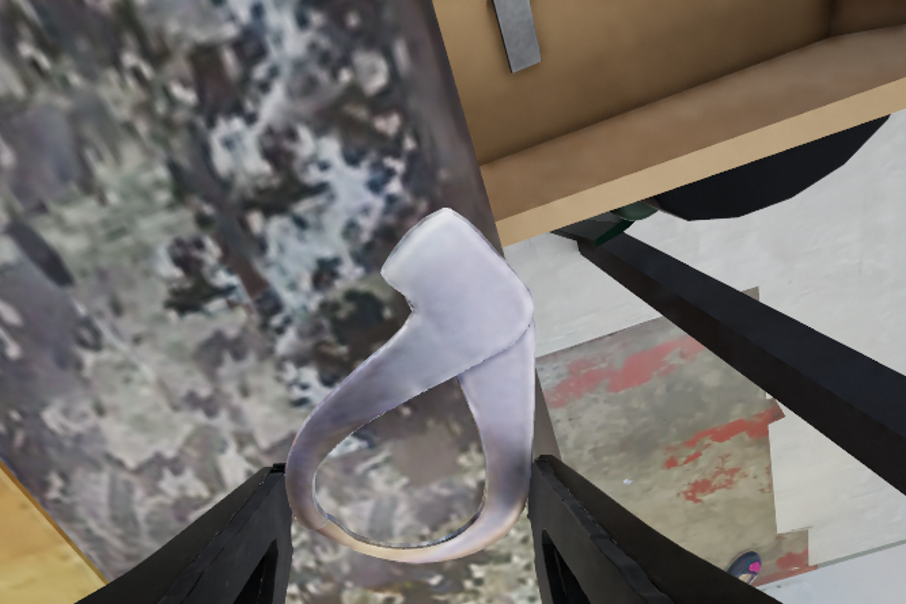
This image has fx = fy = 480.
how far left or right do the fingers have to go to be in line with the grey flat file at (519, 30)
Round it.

Right 5 cm.

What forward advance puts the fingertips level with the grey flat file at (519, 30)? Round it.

About 20 cm.

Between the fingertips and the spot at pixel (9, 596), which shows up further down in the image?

The spot at pixel (9, 596).

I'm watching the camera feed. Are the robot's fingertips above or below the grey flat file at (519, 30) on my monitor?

Below.

